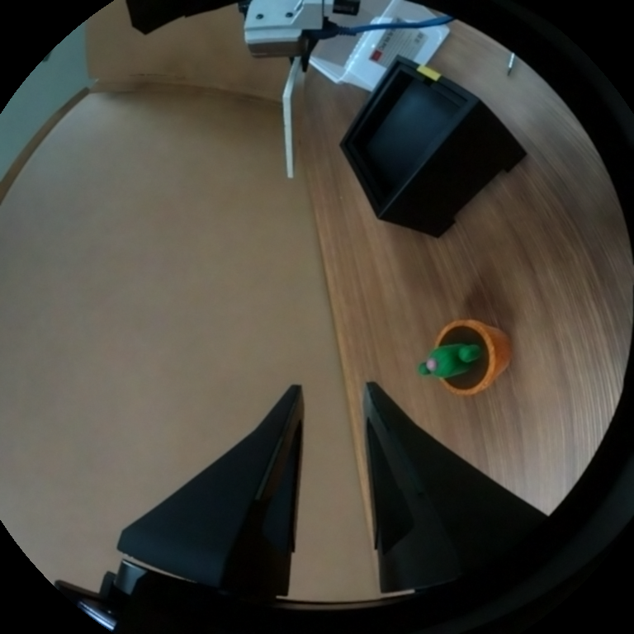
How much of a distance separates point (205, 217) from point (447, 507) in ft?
1.622

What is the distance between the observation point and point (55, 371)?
0.752 feet

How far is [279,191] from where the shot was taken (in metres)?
0.514

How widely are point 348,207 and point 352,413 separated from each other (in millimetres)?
346

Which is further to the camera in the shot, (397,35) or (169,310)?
(169,310)

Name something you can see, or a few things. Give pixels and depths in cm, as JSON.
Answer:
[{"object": "cactus", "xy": [466, 357], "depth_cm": 14.7}, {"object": "plinth", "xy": [413, 118], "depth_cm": 19.0}, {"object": "tile", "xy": [290, 105], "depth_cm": 16.3}]

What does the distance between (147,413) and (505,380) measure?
1.365 ft

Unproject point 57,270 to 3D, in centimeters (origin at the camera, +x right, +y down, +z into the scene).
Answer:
(-42.3, -7.6, 26.5)

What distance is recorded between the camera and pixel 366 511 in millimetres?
350

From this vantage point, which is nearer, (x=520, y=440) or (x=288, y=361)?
(x=520, y=440)

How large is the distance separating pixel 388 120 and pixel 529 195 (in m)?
0.168

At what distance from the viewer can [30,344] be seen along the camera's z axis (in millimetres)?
215

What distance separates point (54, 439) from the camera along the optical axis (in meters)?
0.196

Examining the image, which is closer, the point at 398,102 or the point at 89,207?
the point at 398,102

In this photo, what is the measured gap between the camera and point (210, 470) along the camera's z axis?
44 millimetres

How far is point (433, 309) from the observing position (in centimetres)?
26.6

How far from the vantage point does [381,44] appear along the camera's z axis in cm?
18.7

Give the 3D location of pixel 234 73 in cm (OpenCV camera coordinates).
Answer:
(-26.6, -78.2, 53.8)
